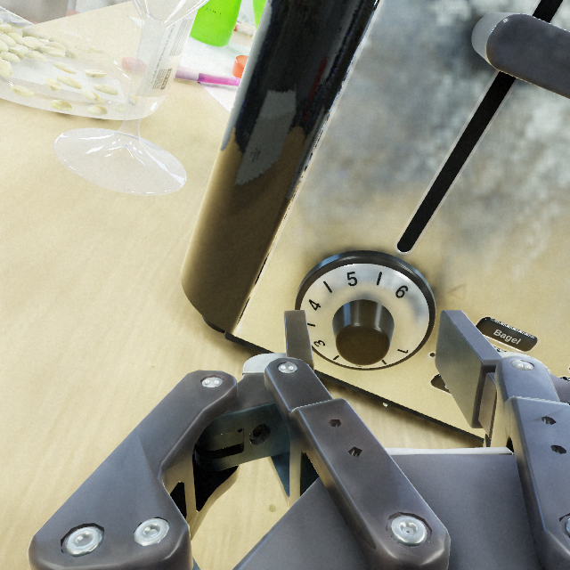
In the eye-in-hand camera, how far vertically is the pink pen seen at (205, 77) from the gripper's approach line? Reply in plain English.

In tool coordinates, the vertical delta from the gripper's pointing axis to the pink pen seen at (205, 77) is 3.8 inches up.

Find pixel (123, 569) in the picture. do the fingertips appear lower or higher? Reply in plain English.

The fingertips are higher in the picture.

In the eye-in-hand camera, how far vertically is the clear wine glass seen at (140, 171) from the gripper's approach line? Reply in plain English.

In tool coordinates, the vertical delta from the gripper's pointing axis to the clear wine glass is 1.4 inches up.

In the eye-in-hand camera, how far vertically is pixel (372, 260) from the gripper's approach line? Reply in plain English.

In tool coordinates, the vertical delta from the gripper's pointing axis to pixel (372, 260) is 0.9 inches up.

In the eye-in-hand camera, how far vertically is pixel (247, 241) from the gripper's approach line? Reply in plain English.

In tool coordinates, the vertical delta from the gripper's pointing axis to pixel (247, 241) is 1.0 inches up.

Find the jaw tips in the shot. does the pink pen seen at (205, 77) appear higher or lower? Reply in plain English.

In the shot, the pink pen seen at (205, 77) appears higher than the jaw tips.

